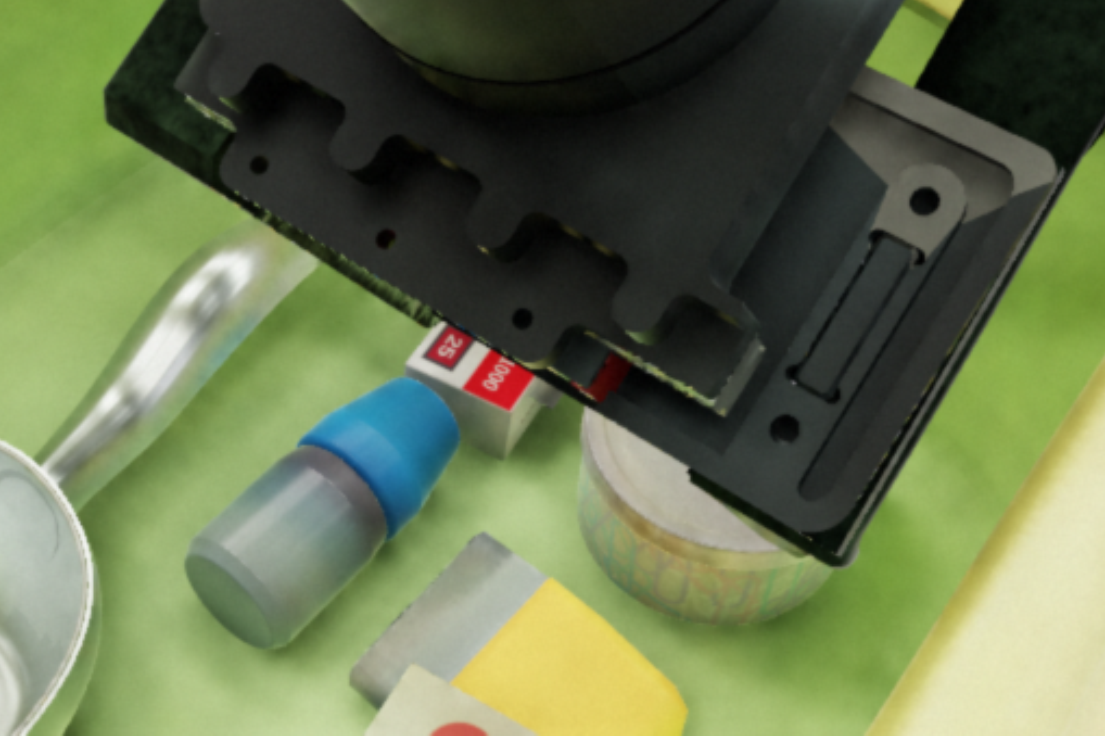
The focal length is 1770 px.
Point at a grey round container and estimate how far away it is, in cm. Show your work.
Position in the image: (704, 587)
Edge pixels: (577, 515), (790, 609)
Span in pixels = sqrt((790 - 577)**2 + (609 - 515)**2) = 233 px
True span ~ 4.8 cm
Depth = focal length * true span / span in pixels = 1770 * 4.8 / 233 = 36.5 cm
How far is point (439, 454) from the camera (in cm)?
36.5
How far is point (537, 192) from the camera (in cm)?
19.6
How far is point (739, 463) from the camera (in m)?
0.20
